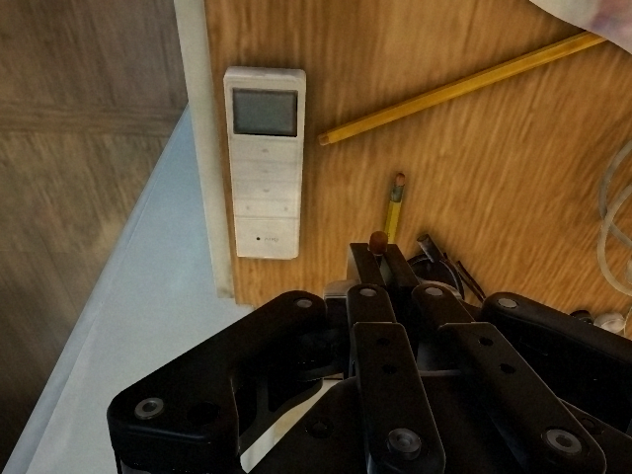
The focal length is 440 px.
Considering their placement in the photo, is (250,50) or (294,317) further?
(250,50)

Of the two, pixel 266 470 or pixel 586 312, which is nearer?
pixel 266 470

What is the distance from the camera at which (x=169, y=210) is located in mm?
463

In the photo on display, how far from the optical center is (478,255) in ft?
1.104

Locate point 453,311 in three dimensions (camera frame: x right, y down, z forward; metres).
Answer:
(0.035, 0.019, 0.114)

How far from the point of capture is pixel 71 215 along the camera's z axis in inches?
48.91

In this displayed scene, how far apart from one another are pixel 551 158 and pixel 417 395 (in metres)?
0.254

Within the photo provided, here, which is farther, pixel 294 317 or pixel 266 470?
pixel 294 317

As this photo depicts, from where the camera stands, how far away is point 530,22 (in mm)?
229

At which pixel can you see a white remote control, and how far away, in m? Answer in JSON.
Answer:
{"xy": [273, 123], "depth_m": 0.246}

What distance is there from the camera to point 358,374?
8.6 cm

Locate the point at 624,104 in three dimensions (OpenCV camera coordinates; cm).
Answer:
(17.9, -7.7, 25.9)

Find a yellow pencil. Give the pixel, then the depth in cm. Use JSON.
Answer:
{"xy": [410, 105], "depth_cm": 24.9}

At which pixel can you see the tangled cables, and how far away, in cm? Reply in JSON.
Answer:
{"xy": [603, 231], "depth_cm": 26.7}

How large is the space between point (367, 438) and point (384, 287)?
65 mm

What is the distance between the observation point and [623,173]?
290mm

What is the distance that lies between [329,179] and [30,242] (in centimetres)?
132.2

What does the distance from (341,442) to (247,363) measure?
0.028 metres

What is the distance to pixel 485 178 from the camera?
0.291m

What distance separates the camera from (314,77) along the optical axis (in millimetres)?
247
